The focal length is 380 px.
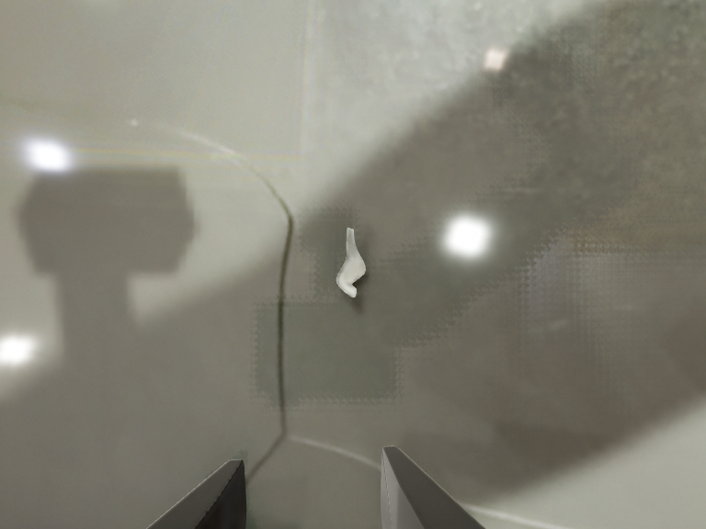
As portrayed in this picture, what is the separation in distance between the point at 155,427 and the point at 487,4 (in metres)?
0.18

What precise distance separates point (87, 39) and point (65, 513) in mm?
159

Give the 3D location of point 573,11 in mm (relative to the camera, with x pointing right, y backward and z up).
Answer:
(72, -130, 83)

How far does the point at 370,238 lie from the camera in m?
0.13

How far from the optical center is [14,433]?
0.12m

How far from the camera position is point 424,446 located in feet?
0.42

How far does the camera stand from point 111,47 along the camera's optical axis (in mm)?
120

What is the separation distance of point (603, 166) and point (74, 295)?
181mm

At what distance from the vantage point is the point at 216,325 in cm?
12.3

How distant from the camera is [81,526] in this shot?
12.1 centimetres

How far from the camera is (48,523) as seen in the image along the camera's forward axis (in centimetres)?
12.0

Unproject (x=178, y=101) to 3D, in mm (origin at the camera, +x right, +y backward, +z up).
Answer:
(-58, -122, 54)

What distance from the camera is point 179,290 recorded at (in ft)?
0.40

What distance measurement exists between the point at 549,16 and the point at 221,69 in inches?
4.32
